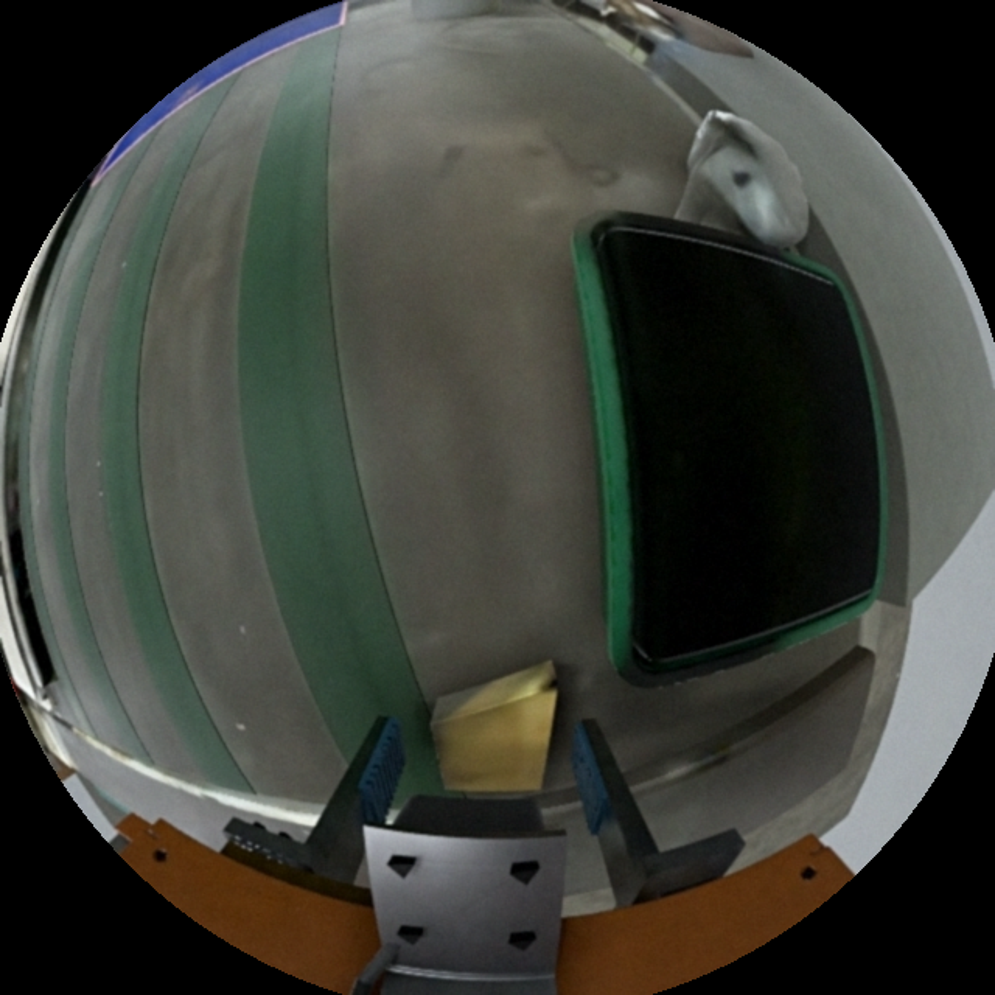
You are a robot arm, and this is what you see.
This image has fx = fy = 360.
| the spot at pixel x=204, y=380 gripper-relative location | 14 cm left, 16 cm up, 2 cm forward |
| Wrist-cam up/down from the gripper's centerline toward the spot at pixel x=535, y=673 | up |
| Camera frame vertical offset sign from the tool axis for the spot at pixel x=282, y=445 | up |
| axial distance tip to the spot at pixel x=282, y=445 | 2 cm |
